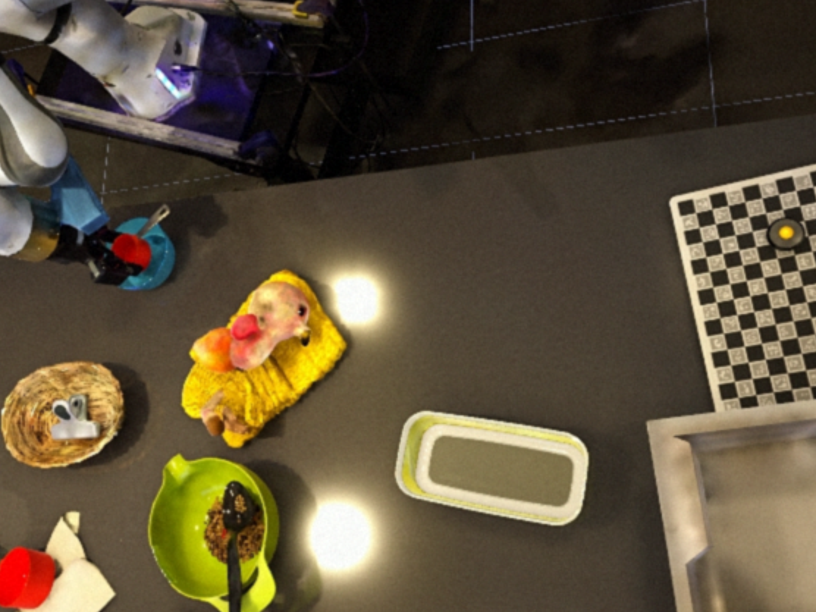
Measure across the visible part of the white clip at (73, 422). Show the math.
Actual size ≈ 7.3 cm
Opposite edges: (72, 395), (75, 438)
Size in pixels = √((75 − 72)² + (438 − 395)²) = 43 px
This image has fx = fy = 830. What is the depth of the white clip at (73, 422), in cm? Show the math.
Depth = focal length × actual size / size in pixels = 830 × 7.3 / 43 = 140.9 cm
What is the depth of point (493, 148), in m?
2.213
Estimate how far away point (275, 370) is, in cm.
120.3
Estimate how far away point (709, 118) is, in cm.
203.2
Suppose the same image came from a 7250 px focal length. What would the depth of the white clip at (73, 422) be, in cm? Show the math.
Depth = focal length × actual size / size in pixels = 7250 × 7.3 / 43 = 1230.8 cm
